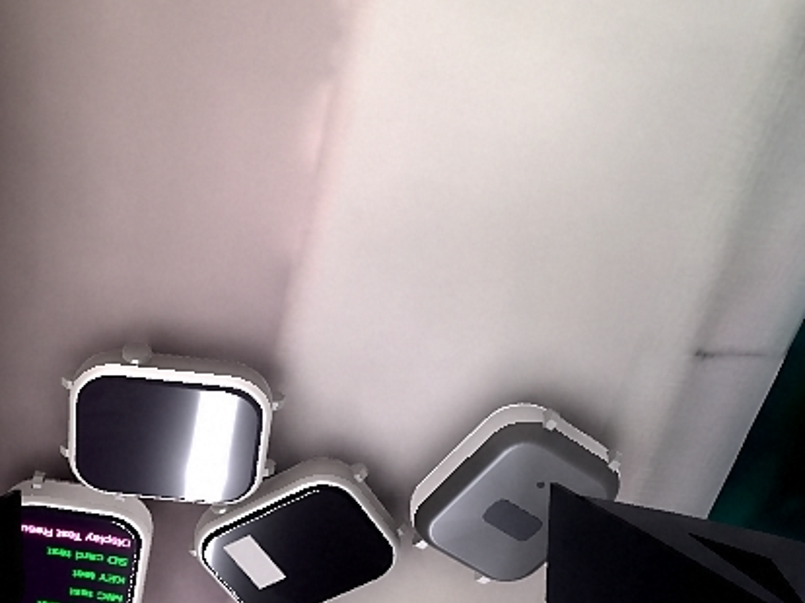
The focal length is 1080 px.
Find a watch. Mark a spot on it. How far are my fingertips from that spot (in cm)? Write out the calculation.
Where the fingertips would meet: pixel (288, 477), depth: about 9.9 cm
Watch: pixel (492, 526), depth: about 25.3 cm
Ahead = object depth - fingertip depth = 25.3 - 9.9 = 15.4 cm
Right of the fingertips: about 4.5 cm
Down from the fingertips: about 4.5 cm
Total distance = sqrt(ahead^2 + right^2 + down^2) = sqrt(15.4^2 + 4.5^2 + 4.5^2) = 16.7 cm
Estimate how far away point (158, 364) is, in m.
0.236
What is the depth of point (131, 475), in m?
0.246
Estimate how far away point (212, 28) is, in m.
0.208
